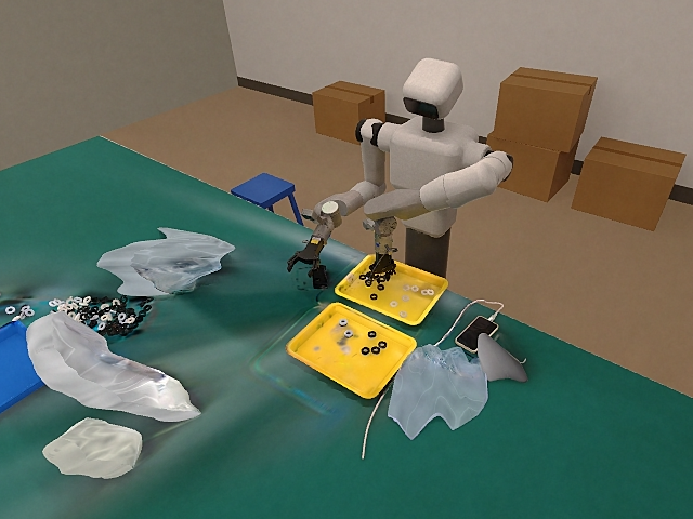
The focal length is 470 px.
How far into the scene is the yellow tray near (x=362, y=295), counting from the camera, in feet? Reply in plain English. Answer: Somewhere near 5.4 feet.
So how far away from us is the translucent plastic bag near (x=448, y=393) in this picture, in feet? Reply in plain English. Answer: I'd estimate 4.2 feet.
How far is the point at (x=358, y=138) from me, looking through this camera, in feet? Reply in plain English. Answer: That's 5.4 feet.
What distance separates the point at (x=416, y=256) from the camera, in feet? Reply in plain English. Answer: The point at (x=416, y=256) sits about 5.8 feet away.
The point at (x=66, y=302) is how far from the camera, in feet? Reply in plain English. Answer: Somewhere near 5.5 feet.
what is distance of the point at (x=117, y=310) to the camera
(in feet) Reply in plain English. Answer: About 5.3 feet.
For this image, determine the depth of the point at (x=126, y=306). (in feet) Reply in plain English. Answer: Approximately 5.4 feet.
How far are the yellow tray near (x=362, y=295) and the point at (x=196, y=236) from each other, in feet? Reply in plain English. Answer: Somewhere around 2.2 feet.
